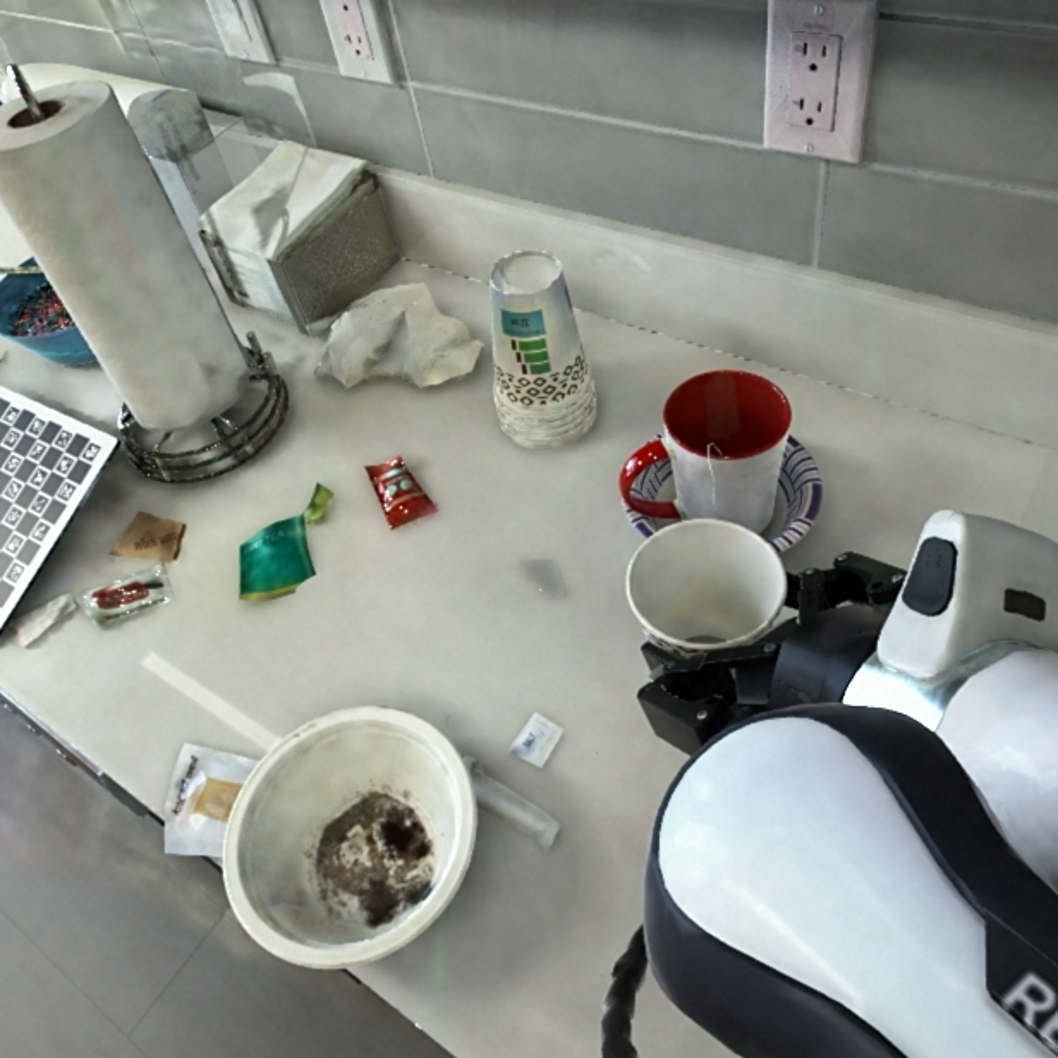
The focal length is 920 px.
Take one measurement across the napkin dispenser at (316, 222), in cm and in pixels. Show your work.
Physical size: about 21.4 cm
Edge pixels: (231, 302), (370, 173)
Size in the image = sqrt((370 - 231)^2 + (302 - 173)^2) = 190 px
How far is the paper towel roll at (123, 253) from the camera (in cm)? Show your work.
Physical size: about 27.8 cm
Edge pixels: (41, 123), (224, 411)
Size in the image = sqrt((224 - 41)^2 + (411 - 123)^2) = 341 px
Depth = focal length * physical size / size in the image = 920 * 27.8 / 341 = 75.0 cm
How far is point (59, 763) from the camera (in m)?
1.69
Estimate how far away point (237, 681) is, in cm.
71.1
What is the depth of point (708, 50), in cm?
67.2
